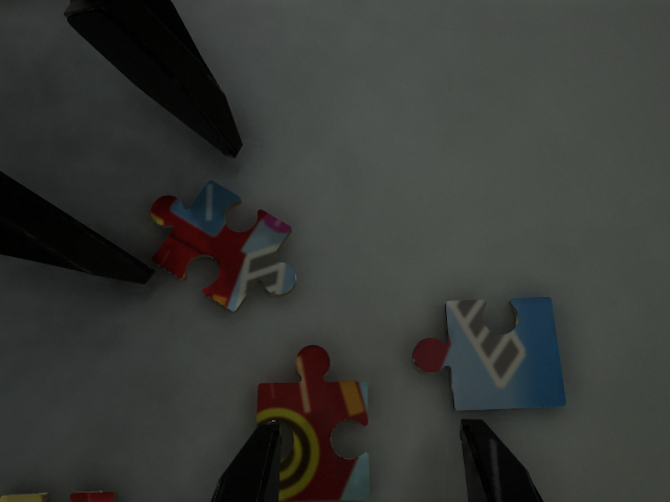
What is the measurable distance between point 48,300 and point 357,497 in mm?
104

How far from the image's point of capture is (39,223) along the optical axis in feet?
0.410

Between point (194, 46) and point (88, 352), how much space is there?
8.9 centimetres

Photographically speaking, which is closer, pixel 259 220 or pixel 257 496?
pixel 257 496

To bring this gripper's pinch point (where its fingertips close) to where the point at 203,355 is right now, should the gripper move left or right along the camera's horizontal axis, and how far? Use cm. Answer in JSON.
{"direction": "left", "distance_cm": 4.5}

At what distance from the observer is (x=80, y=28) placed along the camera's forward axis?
145 mm

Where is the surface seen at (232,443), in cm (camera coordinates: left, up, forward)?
(2.7, -5.2, 15.5)

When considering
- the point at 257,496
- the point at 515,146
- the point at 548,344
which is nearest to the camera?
the point at 257,496

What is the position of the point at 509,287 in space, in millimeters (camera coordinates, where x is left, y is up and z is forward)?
(-50, -10, 163)

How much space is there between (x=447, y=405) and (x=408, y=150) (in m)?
0.077

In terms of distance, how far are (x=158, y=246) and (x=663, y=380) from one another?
14.8cm

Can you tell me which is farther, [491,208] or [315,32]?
[315,32]

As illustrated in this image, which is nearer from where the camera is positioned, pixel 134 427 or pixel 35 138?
pixel 134 427

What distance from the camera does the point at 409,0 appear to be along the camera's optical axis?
0.194 metres

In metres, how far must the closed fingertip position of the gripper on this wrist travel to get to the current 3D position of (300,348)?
0.041

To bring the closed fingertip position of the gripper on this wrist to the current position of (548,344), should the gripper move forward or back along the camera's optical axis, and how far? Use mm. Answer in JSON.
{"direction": "forward", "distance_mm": 29}

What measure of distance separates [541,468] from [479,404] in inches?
0.90

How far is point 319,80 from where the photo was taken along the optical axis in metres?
0.186

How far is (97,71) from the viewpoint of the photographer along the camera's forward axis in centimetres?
19.1

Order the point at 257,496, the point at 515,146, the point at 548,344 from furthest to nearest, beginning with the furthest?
the point at 515,146
the point at 548,344
the point at 257,496

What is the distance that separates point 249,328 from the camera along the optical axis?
16.4 centimetres

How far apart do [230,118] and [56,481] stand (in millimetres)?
108

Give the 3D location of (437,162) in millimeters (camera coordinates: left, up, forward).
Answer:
(-32, 27, 176)

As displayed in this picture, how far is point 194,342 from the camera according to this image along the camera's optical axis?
0.536 feet

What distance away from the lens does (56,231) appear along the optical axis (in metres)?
0.128

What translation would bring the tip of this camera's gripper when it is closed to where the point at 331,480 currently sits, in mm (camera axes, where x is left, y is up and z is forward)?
(9, -20, 22)

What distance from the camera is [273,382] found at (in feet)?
0.521
